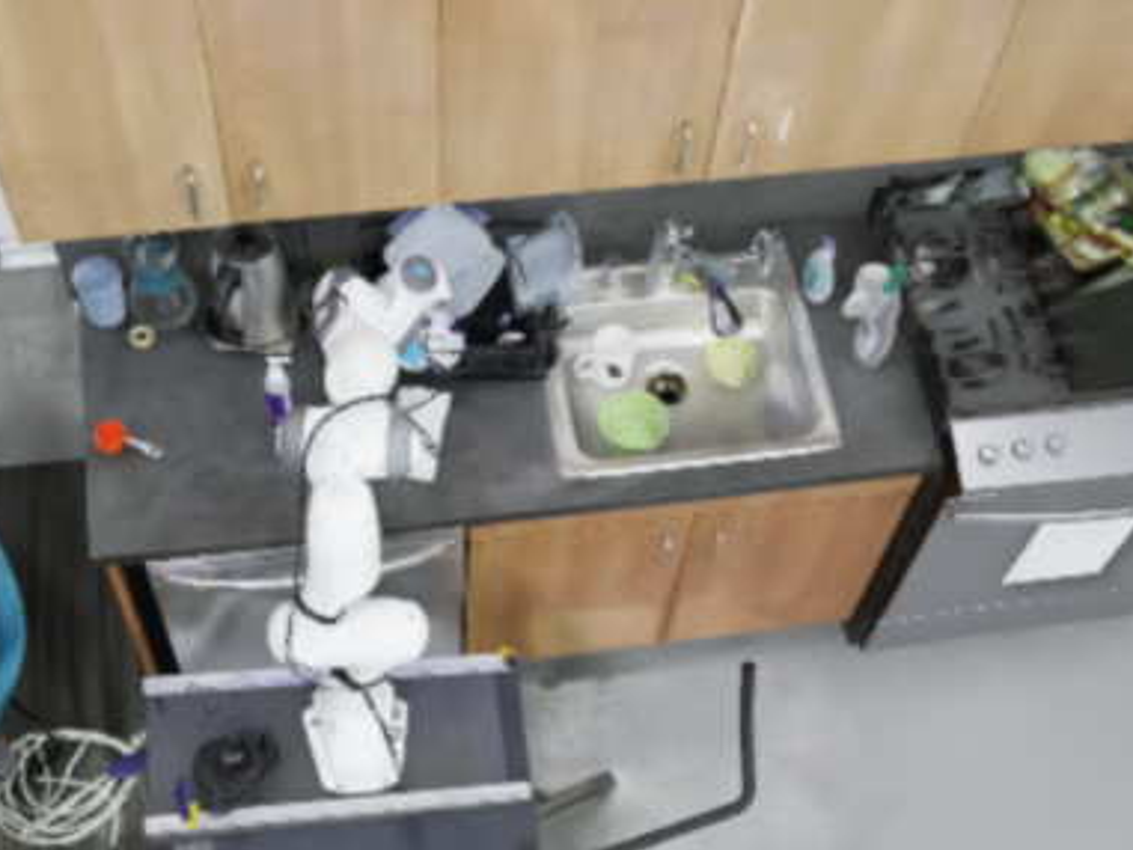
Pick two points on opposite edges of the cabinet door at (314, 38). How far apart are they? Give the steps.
True size: about 34.0 cm
Opposite edges: (205, 38), (440, 38)
Size in pixels = 440 - 205 = 235 px
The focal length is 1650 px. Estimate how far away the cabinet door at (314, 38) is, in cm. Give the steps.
Depth = focal length * true size / size in pixels = 1650 * 34.0 / 235 = 238.7 cm
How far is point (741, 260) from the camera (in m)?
3.390
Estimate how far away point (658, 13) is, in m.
2.466
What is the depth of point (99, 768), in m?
3.729
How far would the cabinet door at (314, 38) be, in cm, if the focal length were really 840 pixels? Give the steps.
Depth = focal length * true size / size in pixels = 840 * 34.0 / 235 = 121.5 cm
